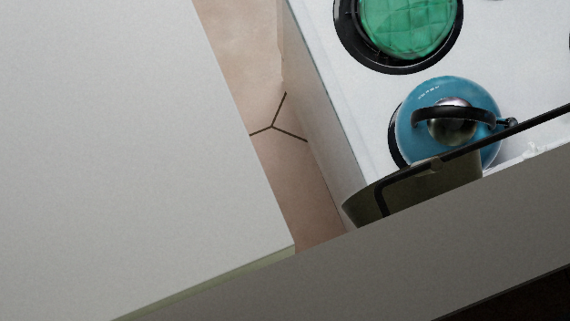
Tell me if the spot at pixel 475,191 is farther away than the spot at pixel 91,183. Write 1 for yes and 0 for no. Answer: 0
Measured from the camera, is the spot at pixel 354,276 farther than the spot at pixel 77,160? Write 1 for yes and 0 for no. Answer: 0
how far away is the spot at pixel 42,98 from the camera in this shot
Measure in m. A rough figure will do. Leave out the unit. Answer: 3.7
distance camera the spot at pixel 181,32
Measure in m. A rough figure will do. Leave out the unit. Answer: 3.7
From where this photo was taken, how far away is the spot at pixel 249,190? Measure in m. A rough figure will do. Leave out the unit. Answer: 3.6
Kindly provide the distance between the spot at pixel 354,276 and the spot at pixel 42,98. Measure in m. A rough figure will do. Leave out the unit. Answer: 0.7
